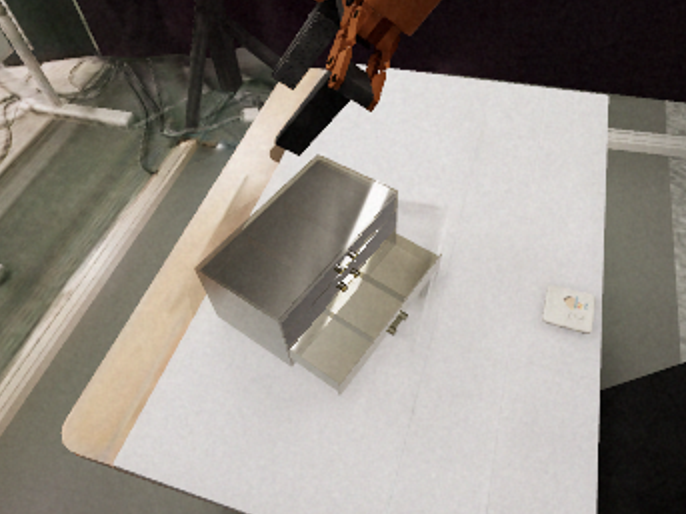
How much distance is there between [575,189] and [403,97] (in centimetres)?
33.9

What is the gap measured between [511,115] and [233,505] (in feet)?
2.381

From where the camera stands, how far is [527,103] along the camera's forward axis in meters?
0.894

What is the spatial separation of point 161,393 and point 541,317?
0.468 m

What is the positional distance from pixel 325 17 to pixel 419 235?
0.394 meters

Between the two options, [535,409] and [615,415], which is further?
[615,415]

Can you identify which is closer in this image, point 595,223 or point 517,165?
point 595,223

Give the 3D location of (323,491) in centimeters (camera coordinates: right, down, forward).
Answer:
(-2.1, 24.2, 52.4)

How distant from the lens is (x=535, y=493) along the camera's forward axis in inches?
20.16

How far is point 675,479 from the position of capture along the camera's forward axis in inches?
27.30

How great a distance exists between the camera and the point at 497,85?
3.053 ft

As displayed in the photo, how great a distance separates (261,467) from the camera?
0.542m

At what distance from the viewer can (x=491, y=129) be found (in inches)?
33.78

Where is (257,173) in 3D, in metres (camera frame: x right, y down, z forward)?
(-0.142, -0.138, 0.855)

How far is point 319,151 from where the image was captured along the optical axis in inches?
33.47

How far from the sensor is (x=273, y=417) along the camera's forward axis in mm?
576

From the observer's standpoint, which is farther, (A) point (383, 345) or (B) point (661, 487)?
(B) point (661, 487)

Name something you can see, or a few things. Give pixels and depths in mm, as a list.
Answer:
- drawer box (351,293): 666 mm
- white square block (563,315): 628 mm
